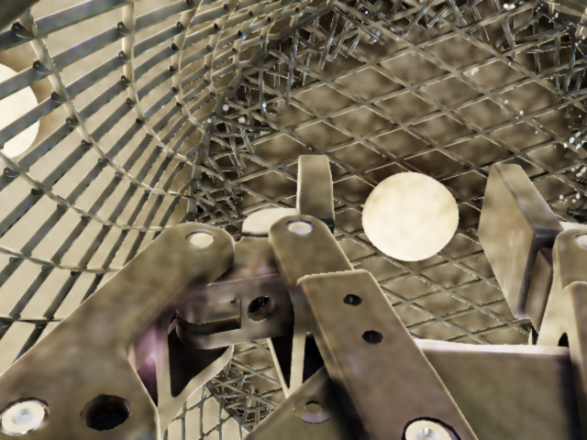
Query: what depth is pixel (342, 173) at
(in centimetres) Answer in a sentence.
Result: I'd estimate 17.2 centimeters.
Query: i need the depth for pixel (573, 188)
(in centimetres) Tell me briefly.
Result: Estimated at 17.3 centimeters.
Query: Give the depth of pixel (563, 142) relative to the camera. (in centimetres) Answer in a sentence.
Result: It's about 16.5 centimeters away.
Query: Farther one, pixel (394, 212) or pixel (366, 327)? Answer in a sentence.
Result: Pixel (394, 212) is farther.
